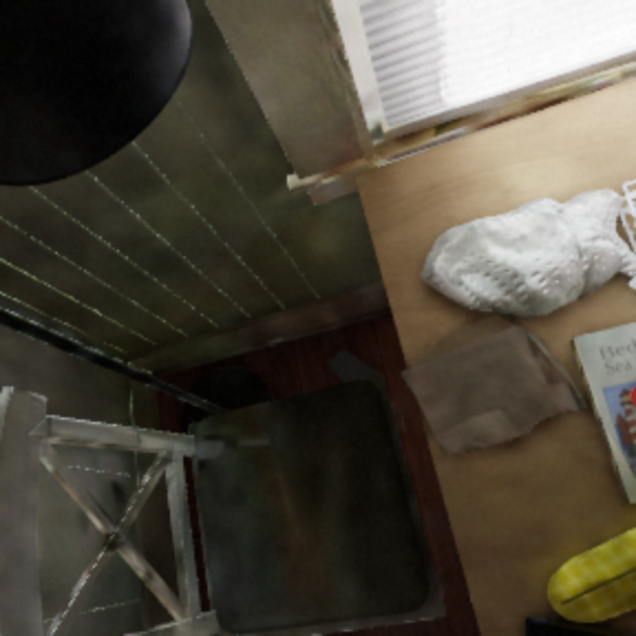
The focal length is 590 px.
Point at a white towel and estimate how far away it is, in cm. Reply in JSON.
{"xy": [473, 259], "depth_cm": 78.2}
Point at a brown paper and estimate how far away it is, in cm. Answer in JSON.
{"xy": [475, 374], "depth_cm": 77.0}
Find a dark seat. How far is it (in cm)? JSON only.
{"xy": [285, 469], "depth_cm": 107.6}
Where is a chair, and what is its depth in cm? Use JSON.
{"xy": [16, 539], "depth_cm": 79.4}
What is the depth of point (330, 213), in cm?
114.5
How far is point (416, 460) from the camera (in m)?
1.465
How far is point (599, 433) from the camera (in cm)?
70.6
